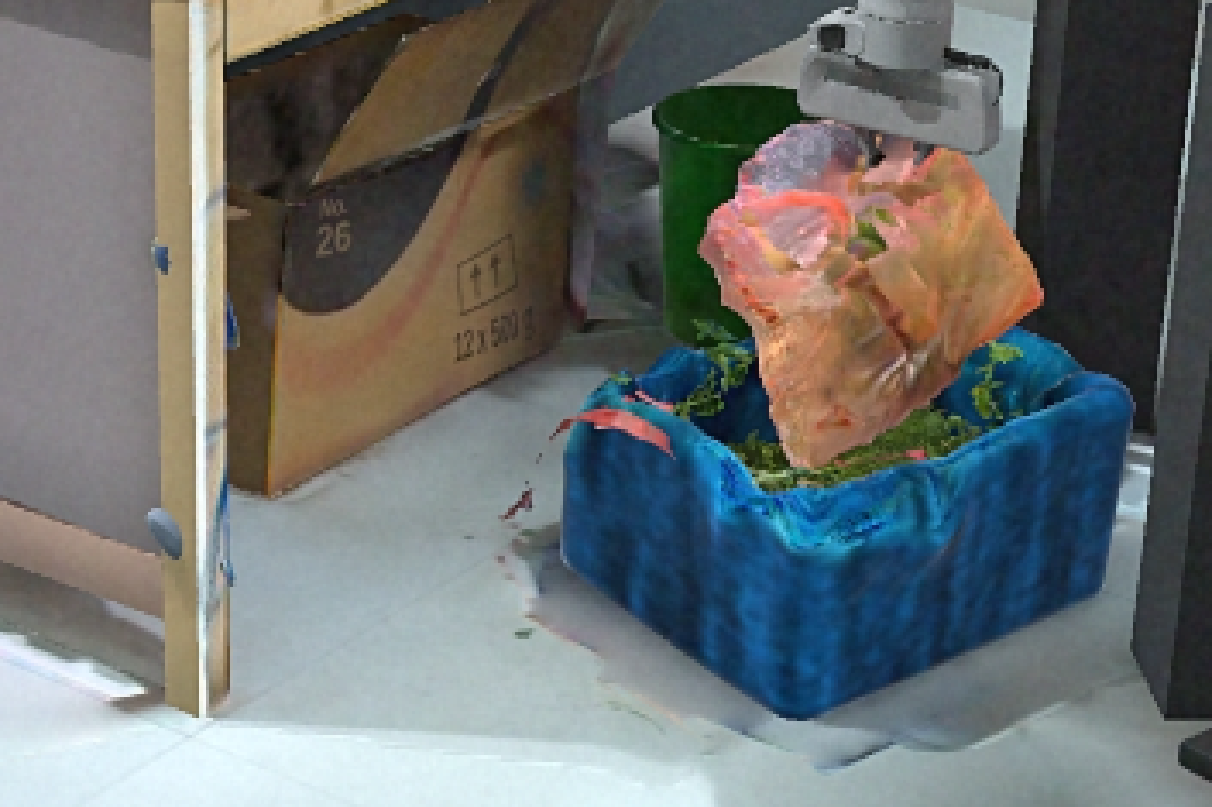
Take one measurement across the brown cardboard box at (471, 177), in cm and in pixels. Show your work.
Real span ≈ 42.8 cm
Edges: (409, 13), (538, 353)
Span in the image = √((538 - 409)² + (353 - 13)²) = 364 px
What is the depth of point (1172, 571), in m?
3.34
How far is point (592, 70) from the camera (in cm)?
394.1
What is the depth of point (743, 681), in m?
3.40
